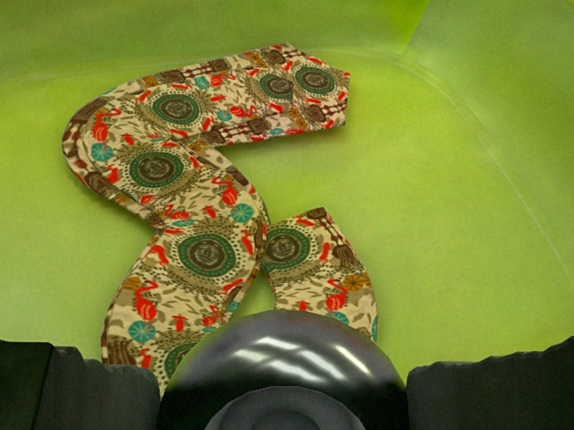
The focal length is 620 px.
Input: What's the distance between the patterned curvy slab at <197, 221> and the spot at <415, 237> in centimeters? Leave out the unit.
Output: 10.7
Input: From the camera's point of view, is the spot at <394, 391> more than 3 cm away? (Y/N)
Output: Y.
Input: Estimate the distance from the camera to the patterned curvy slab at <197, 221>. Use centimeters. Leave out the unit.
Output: 28.3
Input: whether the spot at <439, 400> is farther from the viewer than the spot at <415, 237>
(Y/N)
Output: N.
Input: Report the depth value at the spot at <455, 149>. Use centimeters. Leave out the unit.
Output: 35.3
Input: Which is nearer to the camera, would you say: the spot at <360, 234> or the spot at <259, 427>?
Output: spot at <259, 427>
